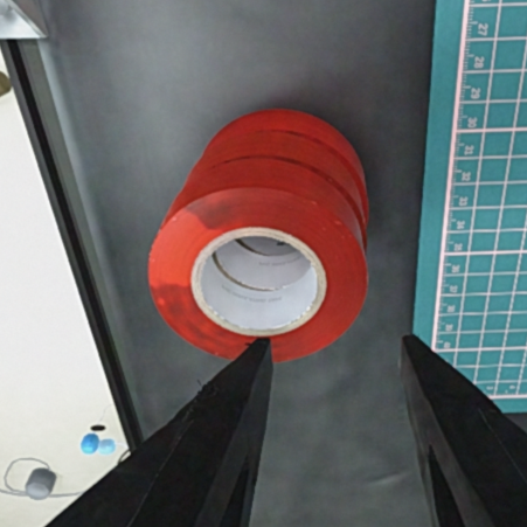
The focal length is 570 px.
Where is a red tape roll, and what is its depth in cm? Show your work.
Pixel: (240, 193)
Edge pixels: (149, 260), (365, 260)
Span in the image = 365 − 149 = 216 px
True span ≈ 5.8 cm
Distance = focal length × true span / span in the image = 570 × 5.8 / 216 = 15.3 cm
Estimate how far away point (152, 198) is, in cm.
20.6
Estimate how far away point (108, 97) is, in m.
0.186
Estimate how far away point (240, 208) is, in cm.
14.4
